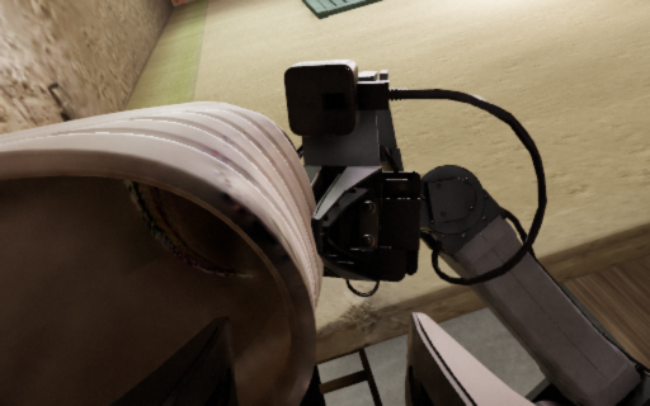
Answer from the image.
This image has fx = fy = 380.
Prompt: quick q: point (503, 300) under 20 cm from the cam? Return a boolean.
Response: False

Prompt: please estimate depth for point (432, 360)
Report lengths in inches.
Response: 2.8 in.

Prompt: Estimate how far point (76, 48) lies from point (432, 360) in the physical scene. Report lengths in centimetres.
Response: 185.8 cm.

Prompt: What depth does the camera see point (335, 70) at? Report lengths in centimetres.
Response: 21.4 cm.

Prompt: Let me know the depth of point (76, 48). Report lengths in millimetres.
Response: 1496 mm.

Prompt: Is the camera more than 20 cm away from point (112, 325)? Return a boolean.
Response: False

